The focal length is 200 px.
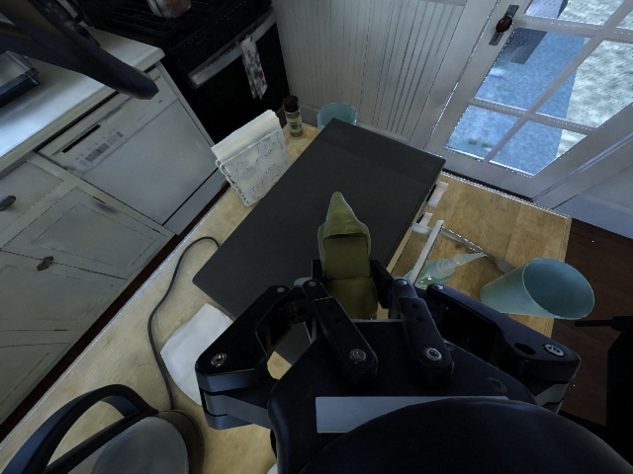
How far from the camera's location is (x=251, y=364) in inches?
2.71

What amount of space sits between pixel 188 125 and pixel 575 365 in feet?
5.275

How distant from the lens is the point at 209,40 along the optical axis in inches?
41.67

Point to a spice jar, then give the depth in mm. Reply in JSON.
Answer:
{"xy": [290, 107], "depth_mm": 549}

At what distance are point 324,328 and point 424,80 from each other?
1636 mm

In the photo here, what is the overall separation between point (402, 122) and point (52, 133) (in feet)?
6.060

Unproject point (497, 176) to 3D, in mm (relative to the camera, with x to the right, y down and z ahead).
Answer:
(1292, -435, 1466)

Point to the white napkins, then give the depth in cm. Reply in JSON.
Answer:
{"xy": [255, 163], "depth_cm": 46.3}

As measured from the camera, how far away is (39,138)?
760 mm

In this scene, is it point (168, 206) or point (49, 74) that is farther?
point (168, 206)

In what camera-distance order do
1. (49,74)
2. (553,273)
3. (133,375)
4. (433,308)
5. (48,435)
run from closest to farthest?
(433,308), (48,435), (553,273), (133,375), (49,74)

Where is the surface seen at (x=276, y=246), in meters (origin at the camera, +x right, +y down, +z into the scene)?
(-0.054, 0.013, 0.274)

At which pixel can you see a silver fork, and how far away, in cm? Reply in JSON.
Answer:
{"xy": [507, 267], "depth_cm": 43.3}

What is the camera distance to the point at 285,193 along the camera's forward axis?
30.8 cm

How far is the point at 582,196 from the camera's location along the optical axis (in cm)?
127.5

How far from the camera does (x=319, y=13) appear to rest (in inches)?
48.51

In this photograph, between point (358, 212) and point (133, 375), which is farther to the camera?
point (133, 375)

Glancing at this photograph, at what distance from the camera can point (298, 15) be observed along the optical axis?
130.1 cm

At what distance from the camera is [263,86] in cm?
139.6

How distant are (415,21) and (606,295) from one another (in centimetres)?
187.7
